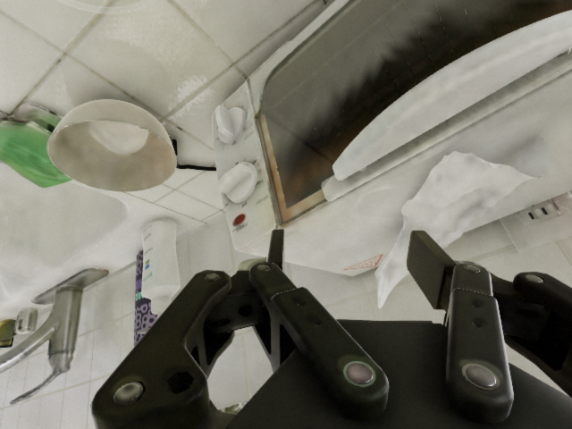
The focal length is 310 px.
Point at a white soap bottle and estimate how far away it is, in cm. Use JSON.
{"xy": [164, 239], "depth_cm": 57.2}
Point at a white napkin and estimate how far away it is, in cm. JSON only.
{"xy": [454, 175], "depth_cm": 20.7}
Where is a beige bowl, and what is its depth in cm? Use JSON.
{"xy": [108, 136], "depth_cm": 38.7}
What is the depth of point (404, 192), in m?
0.244
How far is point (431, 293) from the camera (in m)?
0.134
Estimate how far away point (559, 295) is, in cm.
9.8
